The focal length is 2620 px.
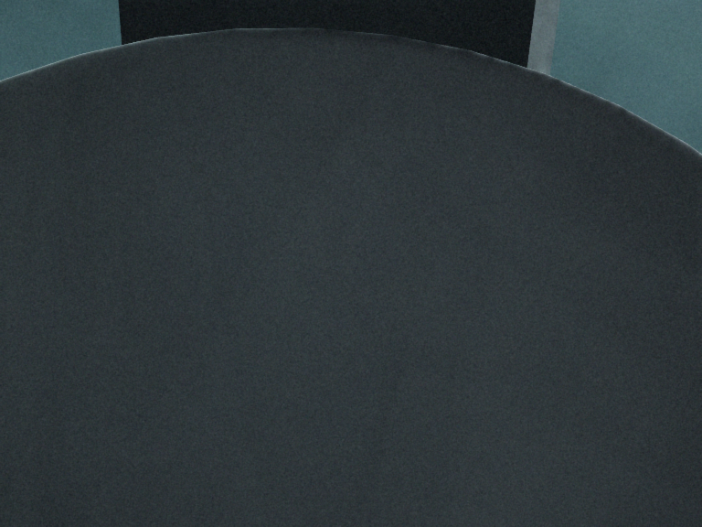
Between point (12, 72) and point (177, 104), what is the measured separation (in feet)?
1.959

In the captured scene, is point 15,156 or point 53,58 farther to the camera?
point 53,58

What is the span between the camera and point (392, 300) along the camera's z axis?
63.0 centimetres

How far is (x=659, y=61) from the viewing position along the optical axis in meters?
1.258

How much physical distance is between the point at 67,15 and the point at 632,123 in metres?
0.644

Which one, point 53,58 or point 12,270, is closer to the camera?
point 12,270

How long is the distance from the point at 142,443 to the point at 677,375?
127 mm

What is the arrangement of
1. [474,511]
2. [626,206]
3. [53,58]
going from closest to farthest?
[474,511] < [626,206] < [53,58]

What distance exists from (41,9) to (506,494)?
28.08 inches

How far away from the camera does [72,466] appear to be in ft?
1.977

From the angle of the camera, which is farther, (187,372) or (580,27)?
(580,27)

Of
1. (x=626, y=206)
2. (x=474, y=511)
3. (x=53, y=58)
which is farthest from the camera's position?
(x=53, y=58)

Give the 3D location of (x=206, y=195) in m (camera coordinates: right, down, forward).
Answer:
(-0.036, -0.017, 0.646)

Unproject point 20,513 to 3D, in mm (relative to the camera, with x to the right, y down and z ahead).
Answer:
(-75, 57, 595)

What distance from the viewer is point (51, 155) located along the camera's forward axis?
2.140 feet

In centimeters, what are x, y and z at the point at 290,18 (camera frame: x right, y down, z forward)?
(-2.0, -8.2, 87.5)

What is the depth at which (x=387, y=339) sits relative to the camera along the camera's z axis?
24.57 inches

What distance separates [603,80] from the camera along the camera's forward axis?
125.1 centimetres

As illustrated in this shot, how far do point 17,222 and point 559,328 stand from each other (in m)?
0.134

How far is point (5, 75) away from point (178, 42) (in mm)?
584

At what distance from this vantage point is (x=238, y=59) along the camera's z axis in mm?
671

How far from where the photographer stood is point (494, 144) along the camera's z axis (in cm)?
65.7

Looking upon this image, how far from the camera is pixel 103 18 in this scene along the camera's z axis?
4.150 ft
